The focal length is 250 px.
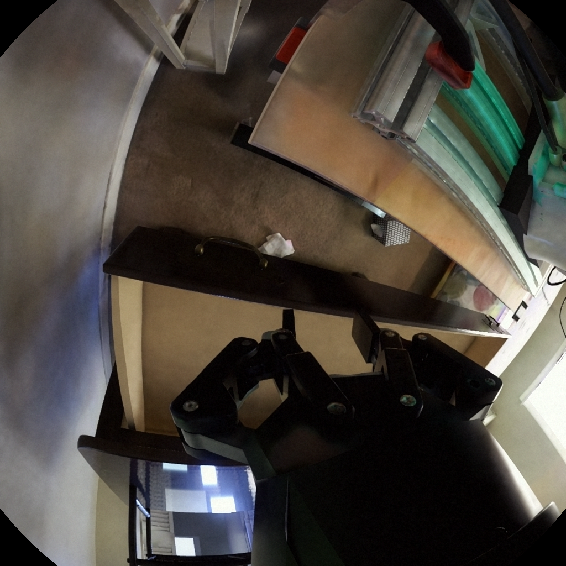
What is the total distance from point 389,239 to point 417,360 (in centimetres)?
93.2

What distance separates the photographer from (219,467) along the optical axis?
24.9cm

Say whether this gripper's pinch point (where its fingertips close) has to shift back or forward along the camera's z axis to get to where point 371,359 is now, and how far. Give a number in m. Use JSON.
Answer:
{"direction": "back", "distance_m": 0.036}

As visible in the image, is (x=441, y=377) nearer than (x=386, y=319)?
Yes

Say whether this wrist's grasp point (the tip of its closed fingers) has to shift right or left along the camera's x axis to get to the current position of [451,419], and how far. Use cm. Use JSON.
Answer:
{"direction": "right", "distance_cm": 3.2}

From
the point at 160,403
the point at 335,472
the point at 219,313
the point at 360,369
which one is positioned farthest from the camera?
the point at 360,369

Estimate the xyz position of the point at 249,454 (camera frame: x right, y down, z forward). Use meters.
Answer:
(-0.010, 0.052, 0.063)

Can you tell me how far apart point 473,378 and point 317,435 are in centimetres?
7.4

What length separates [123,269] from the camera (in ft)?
0.508

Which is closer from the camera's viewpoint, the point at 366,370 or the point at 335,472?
the point at 335,472

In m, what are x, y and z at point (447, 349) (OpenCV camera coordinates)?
(0.085, 0.034, 0.105)

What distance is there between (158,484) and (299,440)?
1.311 feet

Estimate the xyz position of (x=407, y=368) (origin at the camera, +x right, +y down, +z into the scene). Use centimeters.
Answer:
(5.0, 3.4, 8.7)

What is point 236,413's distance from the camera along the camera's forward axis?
76 millimetres

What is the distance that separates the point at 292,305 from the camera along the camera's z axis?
0.206 meters

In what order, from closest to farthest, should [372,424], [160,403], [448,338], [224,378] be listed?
[372,424]
[224,378]
[160,403]
[448,338]

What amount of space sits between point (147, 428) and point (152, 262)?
423mm

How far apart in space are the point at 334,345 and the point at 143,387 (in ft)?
1.030

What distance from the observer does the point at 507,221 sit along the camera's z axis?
186 millimetres

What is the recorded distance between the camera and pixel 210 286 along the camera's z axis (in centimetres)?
18.0

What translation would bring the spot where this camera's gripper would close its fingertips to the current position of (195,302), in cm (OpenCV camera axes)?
(-13.0, -0.4, 10.7)

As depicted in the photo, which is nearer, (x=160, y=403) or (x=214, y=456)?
(x=214, y=456)

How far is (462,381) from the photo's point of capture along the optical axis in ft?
0.266

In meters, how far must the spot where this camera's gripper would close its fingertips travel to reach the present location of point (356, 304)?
0.084

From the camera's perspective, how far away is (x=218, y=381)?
0.089 meters

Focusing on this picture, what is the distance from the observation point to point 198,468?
0.243 meters

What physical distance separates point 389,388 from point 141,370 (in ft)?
1.153
